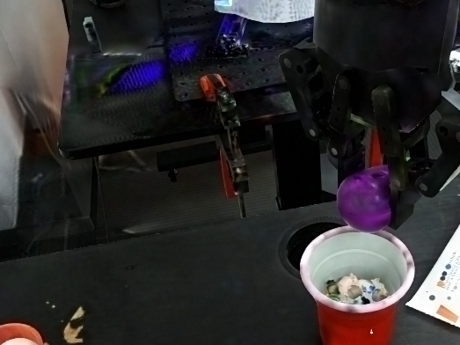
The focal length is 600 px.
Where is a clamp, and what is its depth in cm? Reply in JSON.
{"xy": [224, 98], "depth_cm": 66.3}
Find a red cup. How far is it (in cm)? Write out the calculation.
Position in the image: (339, 325)
Edge pixels: (317, 309), (413, 279)
Apparent size = sqrt((413 - 317)^2 + (309 - 279)^2) = 101 px
Physical size: about 7.2 cm
Depth = focal length * physical size / apparent size = 600 * 7.2 / 101 = 42.8 cm
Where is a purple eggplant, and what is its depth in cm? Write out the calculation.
Position in the image: (366, 215)
Edge pixels: (362, 170), (364, 233)
Apparent size = sqrt((364 - 362)^2 + (233 - 170)^2) = 63 px
Physical size: about 4.1 cm
Depth = focal length * physical size / apparent size = 600 * 4.1 / 63 = 39.0 cm
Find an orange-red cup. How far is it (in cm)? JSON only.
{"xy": [0, 334], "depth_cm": 48.4}
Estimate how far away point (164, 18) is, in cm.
87.2
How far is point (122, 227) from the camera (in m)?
1.703
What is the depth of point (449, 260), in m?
0.528
